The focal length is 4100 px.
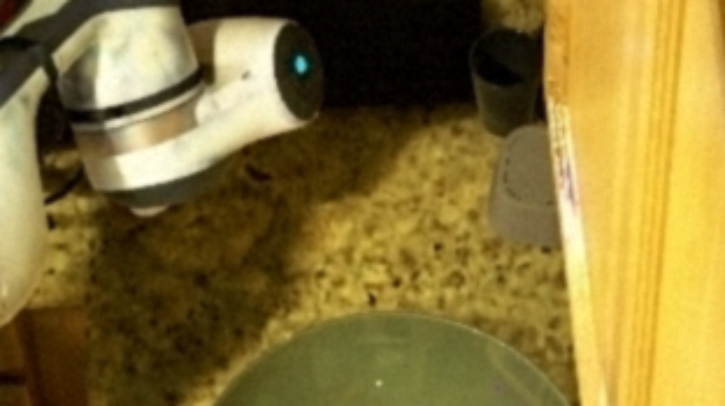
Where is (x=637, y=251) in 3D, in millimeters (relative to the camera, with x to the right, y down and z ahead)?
(133, 24, 1980)

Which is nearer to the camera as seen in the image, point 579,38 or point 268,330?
point 579,38

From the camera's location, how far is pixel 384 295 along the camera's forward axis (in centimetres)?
309.8

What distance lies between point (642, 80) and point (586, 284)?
23.88 inches

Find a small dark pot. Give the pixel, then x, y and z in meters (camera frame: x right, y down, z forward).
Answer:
[503,110], at (0.107, -0.071, 3.112)

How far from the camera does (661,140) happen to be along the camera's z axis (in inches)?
73.48

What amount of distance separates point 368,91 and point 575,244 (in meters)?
0.693

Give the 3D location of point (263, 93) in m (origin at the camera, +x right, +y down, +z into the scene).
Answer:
(-0.068, -0.075, 2.809)

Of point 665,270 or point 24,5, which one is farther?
point 24,5

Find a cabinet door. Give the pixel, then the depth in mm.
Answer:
[714, 249], 1706 mm

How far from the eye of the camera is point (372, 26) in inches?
125.87

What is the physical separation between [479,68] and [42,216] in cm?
58.0

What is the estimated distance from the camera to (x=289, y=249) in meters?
3.118

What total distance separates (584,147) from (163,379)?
728 millimetres

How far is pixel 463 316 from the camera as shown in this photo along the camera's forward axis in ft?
10.130

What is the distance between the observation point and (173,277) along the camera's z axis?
310.9cm

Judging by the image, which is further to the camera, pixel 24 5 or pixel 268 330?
pixel 268 330

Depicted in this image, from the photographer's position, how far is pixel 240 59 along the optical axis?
9.256 ft

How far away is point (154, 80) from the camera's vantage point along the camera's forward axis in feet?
9.085
